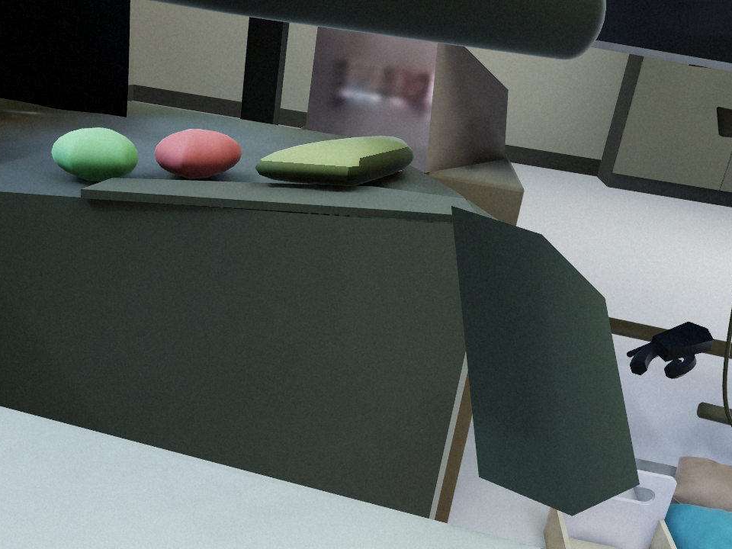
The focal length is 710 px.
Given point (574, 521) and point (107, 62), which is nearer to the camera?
point (107, 62)

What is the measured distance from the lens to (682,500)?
3.738 ft

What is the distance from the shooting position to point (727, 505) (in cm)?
111.6

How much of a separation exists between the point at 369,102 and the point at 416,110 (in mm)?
55

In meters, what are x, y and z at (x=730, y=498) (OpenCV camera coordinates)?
(0.568, 0.348, 1.118)

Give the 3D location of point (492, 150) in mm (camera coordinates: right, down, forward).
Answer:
(175, -171, 982)

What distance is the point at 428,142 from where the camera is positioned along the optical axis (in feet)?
2.716

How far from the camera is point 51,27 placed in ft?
1.878

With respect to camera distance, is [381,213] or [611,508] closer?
[381,213]

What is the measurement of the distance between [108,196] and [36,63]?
29.9cm

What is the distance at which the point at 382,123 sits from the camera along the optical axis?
825 mm

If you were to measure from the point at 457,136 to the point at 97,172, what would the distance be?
22.53 inches

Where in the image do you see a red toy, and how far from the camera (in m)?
(205, 162), 0.422 m

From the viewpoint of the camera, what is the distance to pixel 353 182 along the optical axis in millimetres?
447

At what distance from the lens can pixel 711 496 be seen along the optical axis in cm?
112.4

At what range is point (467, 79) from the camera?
87.1 cm

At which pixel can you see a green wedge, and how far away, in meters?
(358, 154), 0.449 meters

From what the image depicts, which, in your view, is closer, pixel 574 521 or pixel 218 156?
pixel 218 156

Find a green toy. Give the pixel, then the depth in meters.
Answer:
[91, 162], 0.382 meters

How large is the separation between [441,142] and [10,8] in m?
0.479
